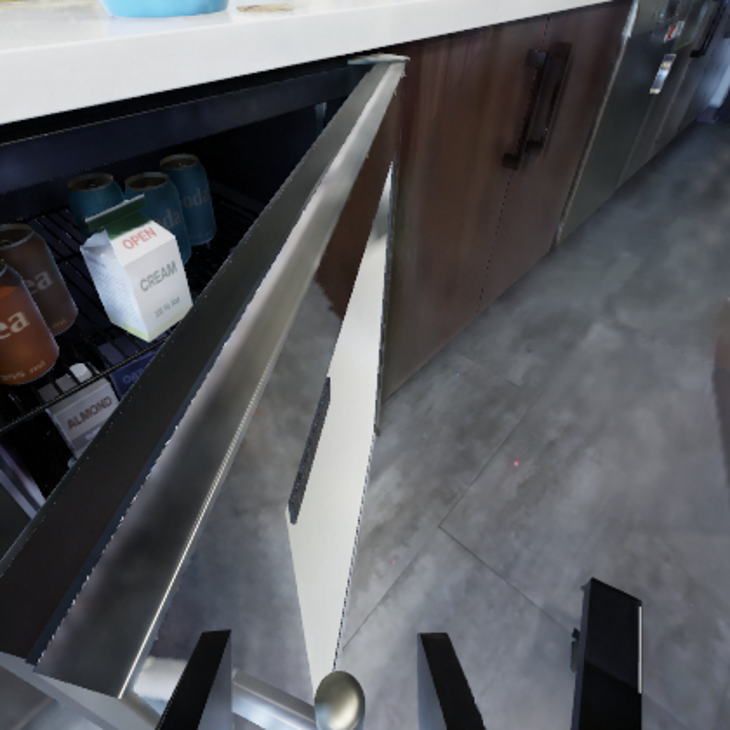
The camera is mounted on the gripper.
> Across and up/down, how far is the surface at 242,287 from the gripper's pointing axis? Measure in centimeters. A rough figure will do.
left by 3cm and up by 9cm
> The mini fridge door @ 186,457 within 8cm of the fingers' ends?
yes
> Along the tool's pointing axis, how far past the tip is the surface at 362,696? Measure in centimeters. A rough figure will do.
~1cm
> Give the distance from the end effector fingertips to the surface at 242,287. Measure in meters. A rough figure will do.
~0.12m
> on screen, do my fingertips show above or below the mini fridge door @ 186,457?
below
